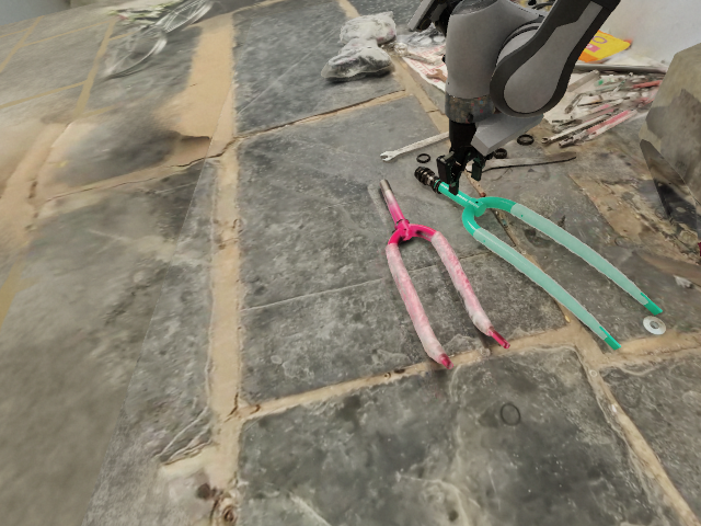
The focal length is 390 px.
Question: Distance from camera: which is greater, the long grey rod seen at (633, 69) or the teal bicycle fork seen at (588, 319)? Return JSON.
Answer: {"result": "long grey rod"}

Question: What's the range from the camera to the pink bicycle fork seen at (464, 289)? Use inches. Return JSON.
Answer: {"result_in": 27.8}

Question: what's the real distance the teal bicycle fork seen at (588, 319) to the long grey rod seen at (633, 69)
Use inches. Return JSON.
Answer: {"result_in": 34.1}

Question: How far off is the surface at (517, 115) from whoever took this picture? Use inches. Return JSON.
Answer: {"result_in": 22.2}

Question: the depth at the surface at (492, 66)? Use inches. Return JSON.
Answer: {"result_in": 23.9}

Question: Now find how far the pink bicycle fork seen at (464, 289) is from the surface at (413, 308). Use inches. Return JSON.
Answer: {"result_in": 3.9}

